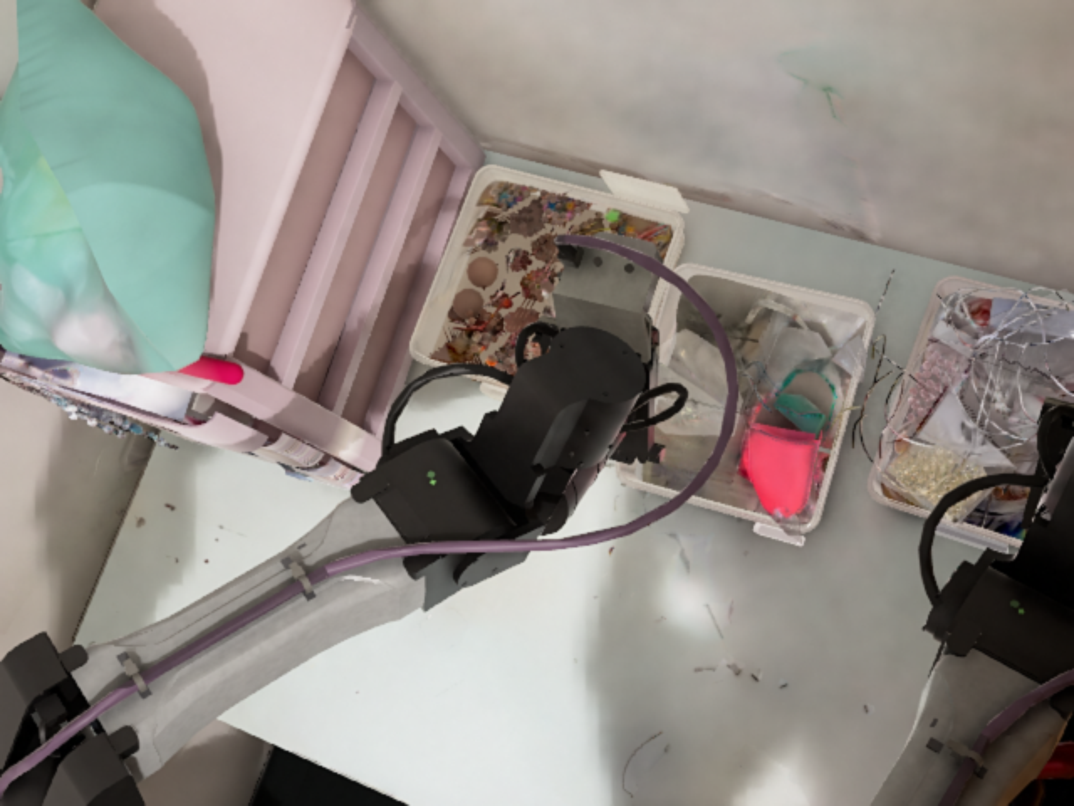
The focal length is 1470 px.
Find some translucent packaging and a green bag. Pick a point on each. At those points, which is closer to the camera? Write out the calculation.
Translucent packaging: at (787, 336), depth ≈ 100.1 cm
Green bag: at (113, 145), depth ≈ 82.7 cm
Compare the depths: 82.7 < 100.1
Closer to the camera: green bag
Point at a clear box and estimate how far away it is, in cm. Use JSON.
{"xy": [777, 531], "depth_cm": 97.5}
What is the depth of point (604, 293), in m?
0.870
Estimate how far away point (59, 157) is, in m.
0.821
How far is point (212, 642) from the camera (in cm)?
74.2
